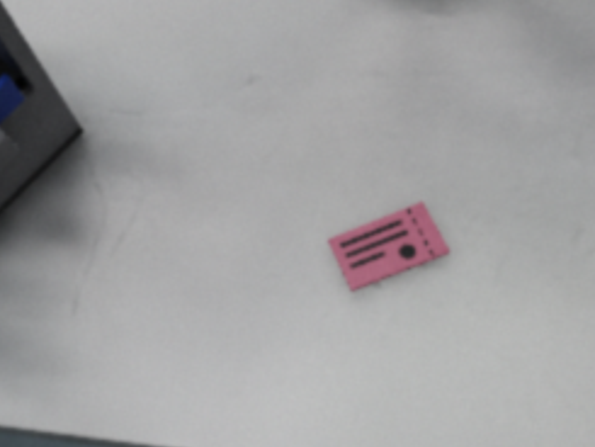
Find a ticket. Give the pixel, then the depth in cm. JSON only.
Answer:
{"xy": [365, 251], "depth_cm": 41.7}

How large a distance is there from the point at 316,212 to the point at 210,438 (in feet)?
0.472

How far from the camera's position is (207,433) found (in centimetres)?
38.1

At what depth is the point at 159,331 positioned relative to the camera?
0.411 meters

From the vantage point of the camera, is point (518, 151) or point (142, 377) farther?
point (518, 151)

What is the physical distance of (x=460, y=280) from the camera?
1.335ft

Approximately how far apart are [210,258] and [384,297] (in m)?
0.102

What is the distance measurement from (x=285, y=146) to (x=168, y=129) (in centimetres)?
7.9

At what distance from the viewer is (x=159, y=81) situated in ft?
1.631

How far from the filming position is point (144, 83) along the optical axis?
0.498m

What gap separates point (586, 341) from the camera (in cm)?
38.5

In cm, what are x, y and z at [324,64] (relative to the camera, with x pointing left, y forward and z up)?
(-1.5, 48.6, 10.0)

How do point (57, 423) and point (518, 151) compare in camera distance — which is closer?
point (57, 423)

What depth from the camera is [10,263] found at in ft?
1.457

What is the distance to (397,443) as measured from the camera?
1.213ft

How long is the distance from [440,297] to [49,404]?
224 millimetres

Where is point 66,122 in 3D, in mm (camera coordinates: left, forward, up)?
(149, 465, 66)
